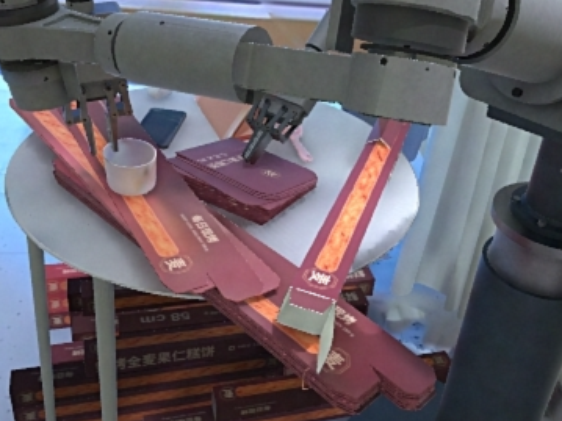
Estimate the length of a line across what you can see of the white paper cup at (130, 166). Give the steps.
True size ≈ 7.2 cm
Edges: (105, 166), (156, 166)
Apparent size = 156 - 105 = 51 px
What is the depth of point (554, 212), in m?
0.868
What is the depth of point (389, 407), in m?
1.439
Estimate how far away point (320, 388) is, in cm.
81.6
